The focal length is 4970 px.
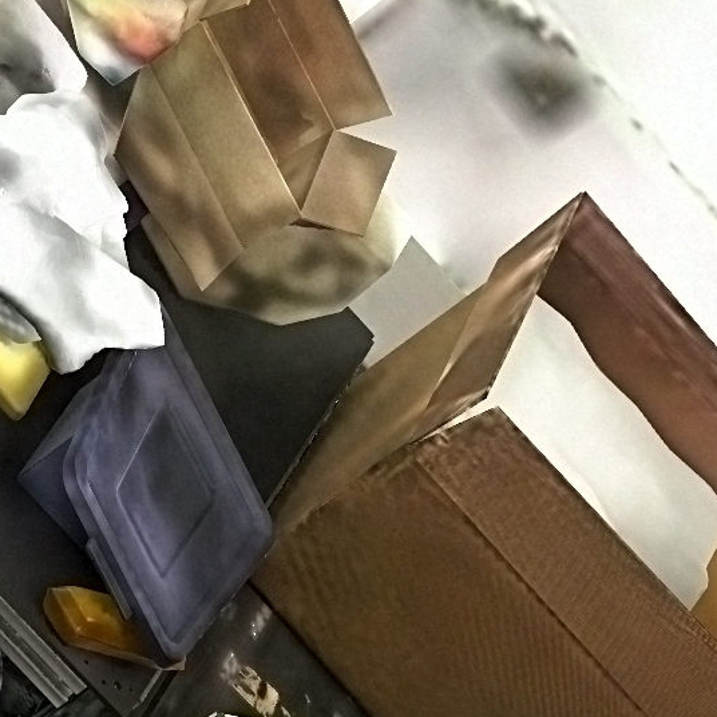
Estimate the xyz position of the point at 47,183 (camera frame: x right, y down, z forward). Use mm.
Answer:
(-307, -172, 4897)

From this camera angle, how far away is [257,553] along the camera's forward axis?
5093 millimetres

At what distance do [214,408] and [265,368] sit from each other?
0.226 meters

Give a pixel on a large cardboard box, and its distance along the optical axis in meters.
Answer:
[546,686], 5.186 meters

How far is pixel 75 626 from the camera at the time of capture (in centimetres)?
481.9

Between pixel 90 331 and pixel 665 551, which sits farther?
pixel 665 551

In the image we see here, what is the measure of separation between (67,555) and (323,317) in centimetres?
64.9

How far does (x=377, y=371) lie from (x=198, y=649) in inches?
20.64

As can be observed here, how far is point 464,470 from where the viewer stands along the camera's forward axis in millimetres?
5077

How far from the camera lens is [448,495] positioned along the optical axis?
5.102 meters

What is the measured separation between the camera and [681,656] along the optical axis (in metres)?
5.101

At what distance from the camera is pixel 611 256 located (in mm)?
5424

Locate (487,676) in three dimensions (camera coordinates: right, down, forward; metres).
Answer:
(0.135, 0.333, 5.204)

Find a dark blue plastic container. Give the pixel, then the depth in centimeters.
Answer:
(143, 464), 495.6 centimeters

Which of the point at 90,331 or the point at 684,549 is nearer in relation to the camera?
the point at 90,331

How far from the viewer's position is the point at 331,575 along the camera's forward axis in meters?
5.210

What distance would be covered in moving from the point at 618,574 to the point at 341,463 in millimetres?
358

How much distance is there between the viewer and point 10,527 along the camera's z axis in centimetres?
488.0
